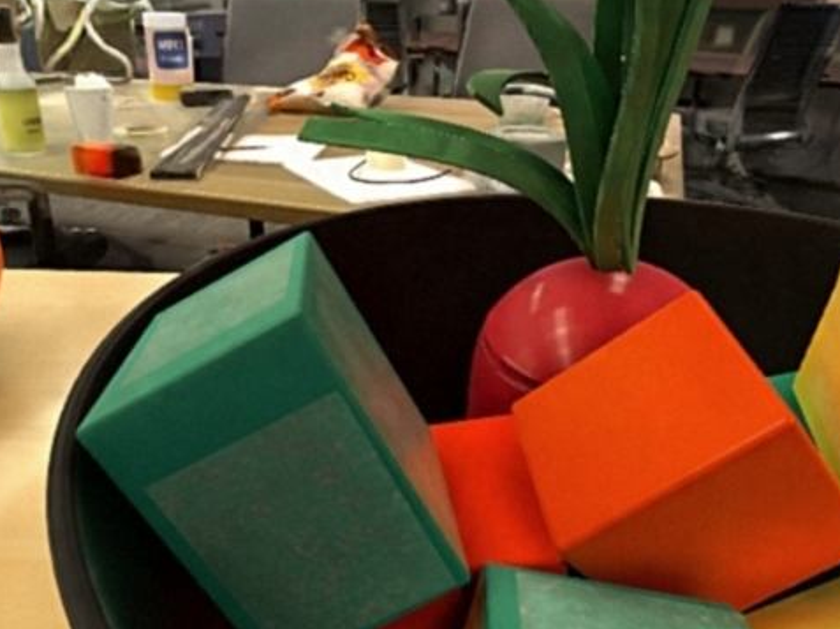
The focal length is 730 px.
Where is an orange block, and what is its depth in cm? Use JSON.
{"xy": [659, 437], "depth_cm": 9.1}
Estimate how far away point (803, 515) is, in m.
0.091
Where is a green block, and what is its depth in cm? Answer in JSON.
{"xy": [346, 480], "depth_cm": 7.9}
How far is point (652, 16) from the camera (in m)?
0.108
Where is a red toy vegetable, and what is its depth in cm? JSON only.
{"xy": [663, 14], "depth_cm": 11.2}
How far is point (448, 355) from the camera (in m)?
0.175
